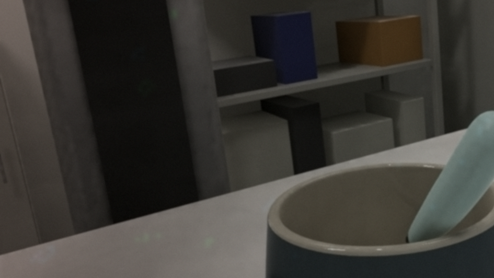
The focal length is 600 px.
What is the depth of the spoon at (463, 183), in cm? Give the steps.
True span ≈ 1.2 cm
Edges: (442, 170), (482, 195)
Span in pixels = √((482 - 442)² + (195 - 170)²) = 47 px
Distance = focal length × true span / span in pixels = 600 × 1.2 / 47 = 15.3 cm
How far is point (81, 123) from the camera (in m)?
0.601
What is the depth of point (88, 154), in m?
0.609
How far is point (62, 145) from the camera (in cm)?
60.1
